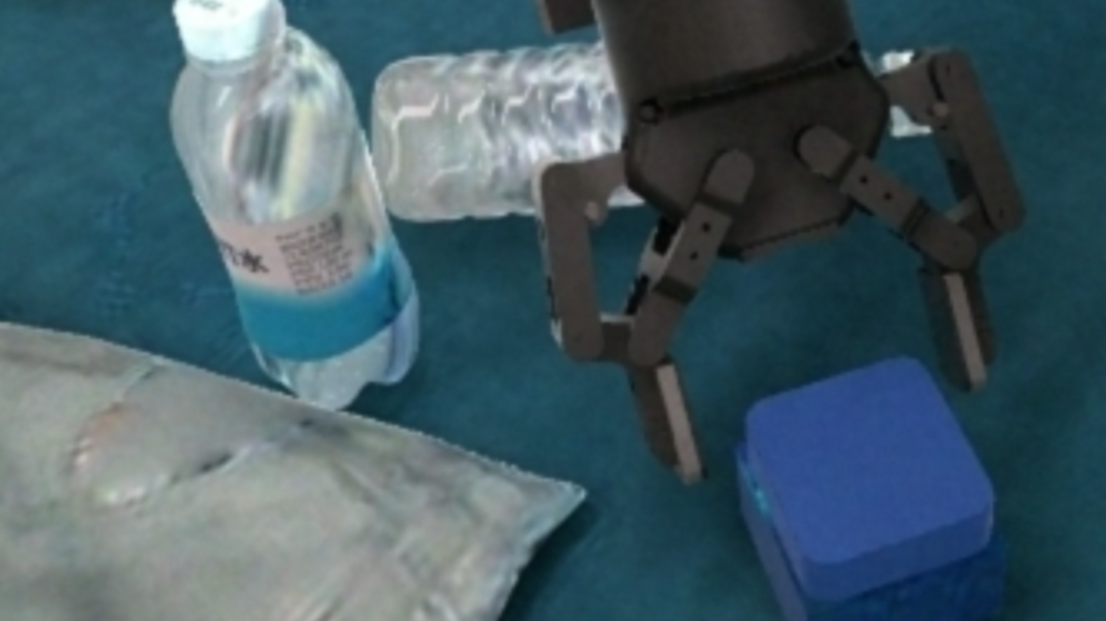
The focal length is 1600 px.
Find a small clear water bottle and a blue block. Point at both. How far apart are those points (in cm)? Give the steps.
Small clear water bottle: at (257, 117), depth ≈ 47.8 cm
Blue block: at (831, 546), depth ≈ 44.9 cm
Difference in the image plane ≈ 20.6 cm
Depth difference = 47.8 − 44.9 = 2.9 cm
Straight-line distance = √(difference in the image plane² + depth difference²) = √(20.6² + 2.9²) = 20.8 cm
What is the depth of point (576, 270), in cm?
46.5
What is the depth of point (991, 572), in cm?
47.2
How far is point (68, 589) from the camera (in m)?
0.50
